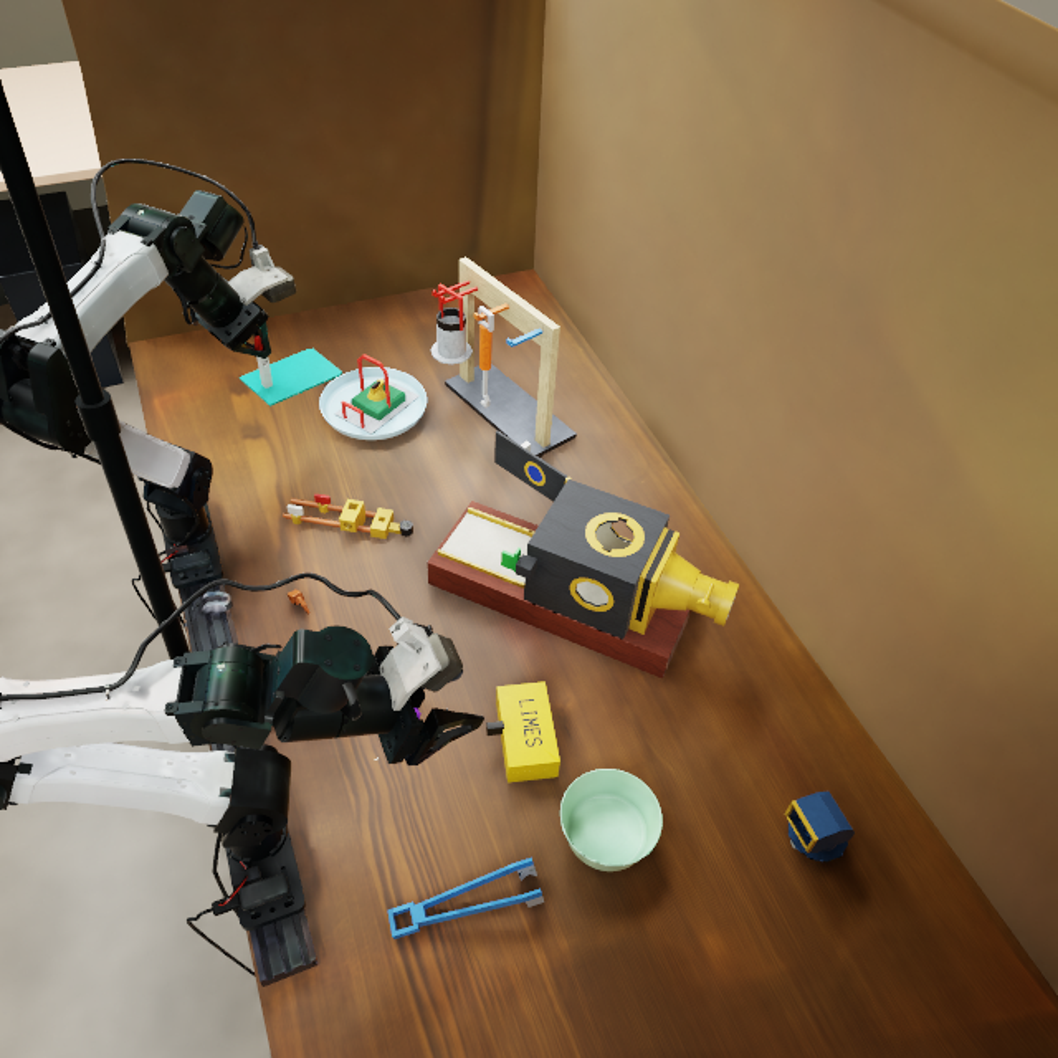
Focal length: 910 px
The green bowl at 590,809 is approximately 12 cm in width.
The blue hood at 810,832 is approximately 7 cm in width.
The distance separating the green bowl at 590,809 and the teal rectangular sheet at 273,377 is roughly 78 cm.
